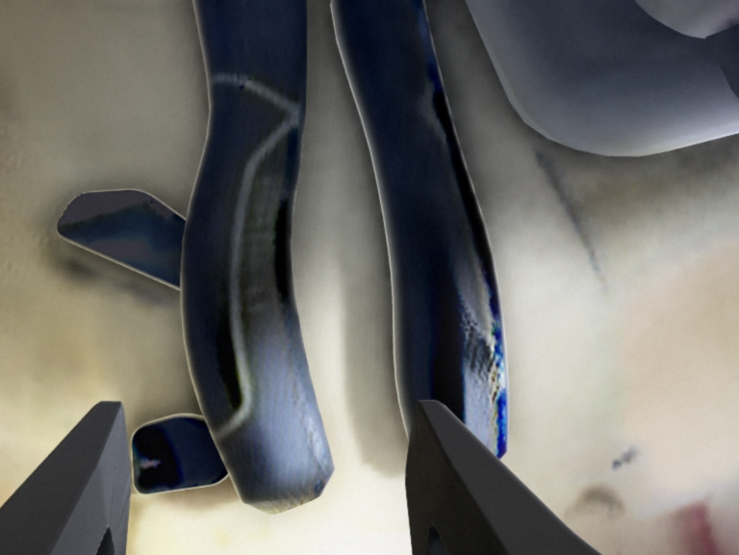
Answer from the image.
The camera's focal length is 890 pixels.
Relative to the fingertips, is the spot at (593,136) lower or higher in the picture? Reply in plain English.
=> The spot at (593,136) is higher in the picture.
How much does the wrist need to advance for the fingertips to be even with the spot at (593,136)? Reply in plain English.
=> It's 79 millimeters.
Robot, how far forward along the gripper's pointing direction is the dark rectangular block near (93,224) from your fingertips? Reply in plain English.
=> Roughly 76 millimeters.
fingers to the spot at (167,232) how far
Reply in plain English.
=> The spot at (167,232) is 79 millimeters away.
